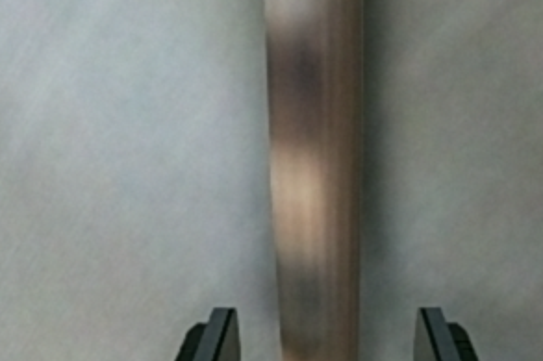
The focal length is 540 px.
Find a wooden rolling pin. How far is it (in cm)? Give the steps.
Location: (310, 271)
Endpoints: (271, 176), (360, 176)
Size in pixels = 360 - 271 = 89 px
Physical size ~ 2.6 cm
Depth = focal length * physical size / size in pixels = 540 * 2.6 / 89 = 15.8 cm
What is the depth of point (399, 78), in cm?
16.1
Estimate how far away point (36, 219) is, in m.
0.180
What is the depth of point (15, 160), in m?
0.170
